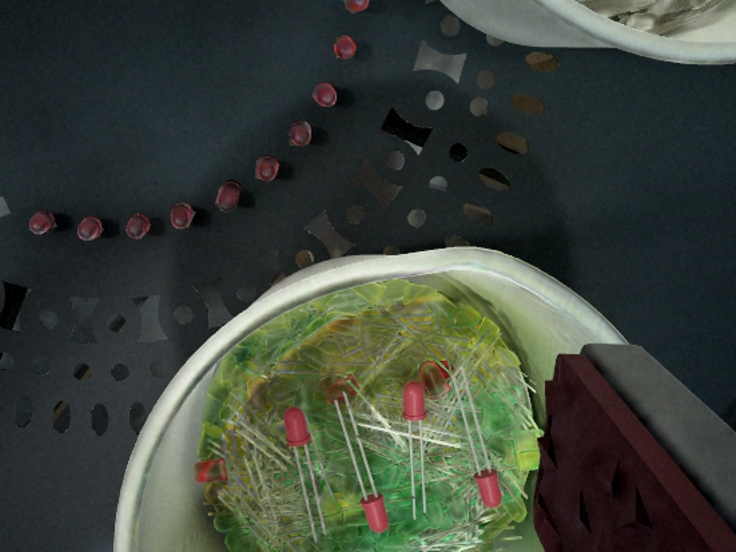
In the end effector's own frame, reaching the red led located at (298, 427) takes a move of 4 millimeters to the right, 57 millimeters down and 114 millimeters forward.
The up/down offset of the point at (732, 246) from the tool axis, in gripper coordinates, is 28 millimeters down.
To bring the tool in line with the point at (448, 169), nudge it right.
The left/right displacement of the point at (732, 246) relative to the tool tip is 125 millimeters to the right.
